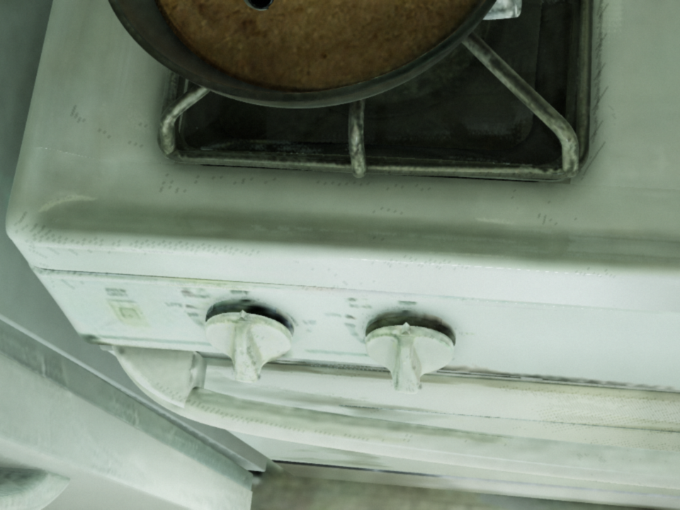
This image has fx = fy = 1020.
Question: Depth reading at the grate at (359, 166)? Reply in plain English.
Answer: Along the camera's viewing axis, the grate at (359, 166) is 20 inches out.

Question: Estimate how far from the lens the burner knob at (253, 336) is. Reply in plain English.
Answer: The depth of the burner knob at (253, 336) is 22 inches.

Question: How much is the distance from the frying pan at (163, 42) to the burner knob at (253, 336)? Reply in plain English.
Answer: Taking depth into account, the frying pan at (163, 42) and the burner knob at (253, 336) are 6 inches apart.

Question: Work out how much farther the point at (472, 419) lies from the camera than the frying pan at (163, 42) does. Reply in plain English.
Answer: The depth offset of the point at (472, 419) relative to the frying pan at (163, 42) is 11 inches.

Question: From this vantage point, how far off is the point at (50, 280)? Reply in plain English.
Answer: Seen from the camera, the point at (50, 280) lies at a depth of 22 inches.

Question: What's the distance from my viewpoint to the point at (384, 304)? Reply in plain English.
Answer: In this image, the depth of the point at (384, 304) is roughly 21 inches.

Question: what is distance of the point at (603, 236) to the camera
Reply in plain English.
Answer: The depth of the point at (603, 236) is 19 inches.

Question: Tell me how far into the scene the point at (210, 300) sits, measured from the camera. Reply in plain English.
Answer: Relative to the camera, the point at (210, 300) sits at a depth of 22 inches.

